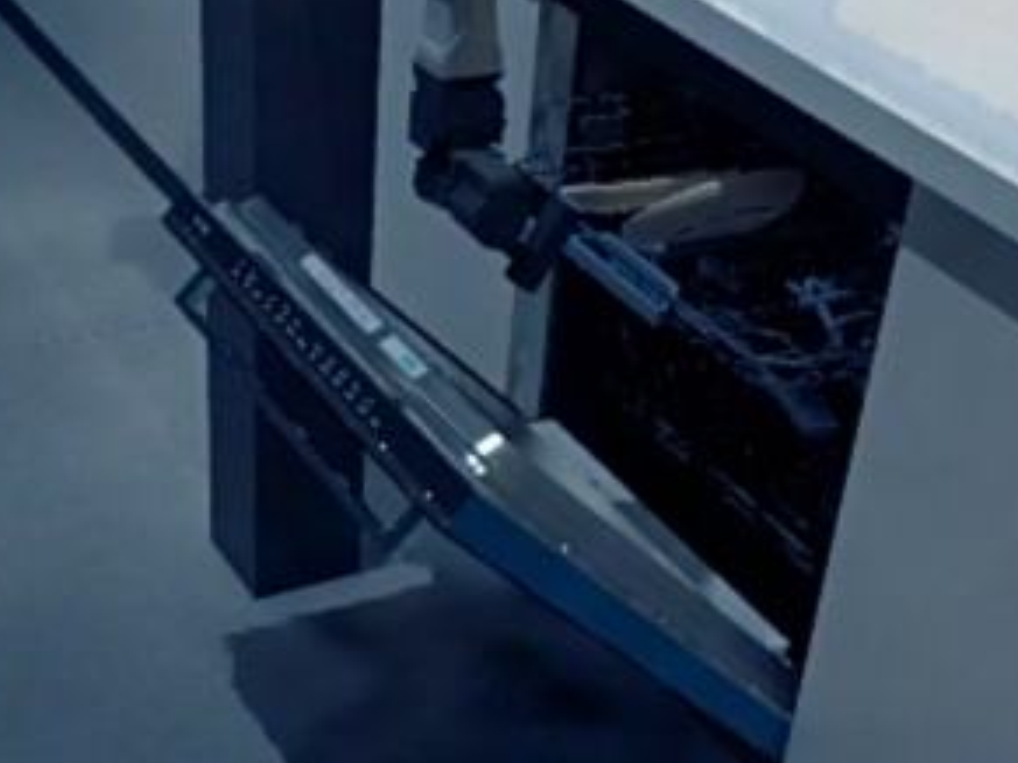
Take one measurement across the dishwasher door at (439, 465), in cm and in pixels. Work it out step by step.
Actual size ≈ 74.1 cm
Opposite edges: (192, 275), (790, 734)
Size in the image = √((790 − 192)² + (734 − 275)²) = 754 px
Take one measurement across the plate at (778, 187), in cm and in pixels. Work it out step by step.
Actual size ≈ 18.1 cm
Opposite edges: (622, 227), (800, 191)
Size in the image = √((800 − 622)² + (227 − 191)²) = 182 px
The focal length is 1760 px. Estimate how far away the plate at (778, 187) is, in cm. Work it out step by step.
Distance = focal length × actual size / size in the image = 1760 × 18.1 / 182 = 175.0 cm
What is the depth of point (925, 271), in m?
1.453
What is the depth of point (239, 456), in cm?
206.3
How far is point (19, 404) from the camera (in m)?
2.428
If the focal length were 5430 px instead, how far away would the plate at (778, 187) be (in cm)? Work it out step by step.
Distance = focal length × actual size / size in the image = 5430 × 18.1 / 182 = 540.0 cm
